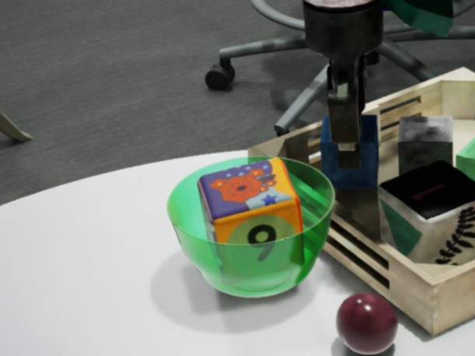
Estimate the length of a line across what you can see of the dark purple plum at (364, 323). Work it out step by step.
Physical size ≈ 5.2 cm
Opposite edges: (335, 323), (397, 323)
Size in the image = 397 − 335 = 62 px
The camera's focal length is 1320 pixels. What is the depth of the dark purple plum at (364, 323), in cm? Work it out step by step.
Depth = focal length × physical size / size in the image = 1320 × 5.2 / 62 = 110.7 cm
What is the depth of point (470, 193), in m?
1.178
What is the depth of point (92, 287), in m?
1.242
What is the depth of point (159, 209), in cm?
135.0
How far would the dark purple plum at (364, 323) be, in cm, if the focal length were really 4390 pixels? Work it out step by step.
Depth = focal length × physical size / size in the image = 4390 × 5.2 / 62 = 368.2 cm
